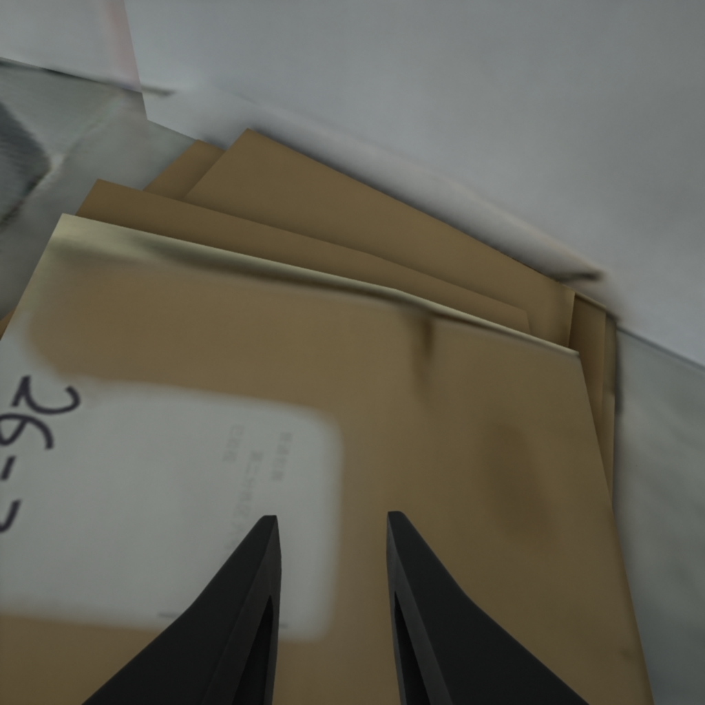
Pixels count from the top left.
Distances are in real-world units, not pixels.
* **Euclidean distance the spot at 392,325 to the spot at 344,186:** 103 mm
* **point-to-point distance the spot at 209,118–the spot at 188,358:** 173 mm
* **the spot at 293,78–the spot at 302,98 distance:** 10 mm
* **the spot at 392,325 distance from viewpoint:** 209 mm
* **farther from camera (the spot at 302,98 vs the spot at 188,358):** The spot at 302,98
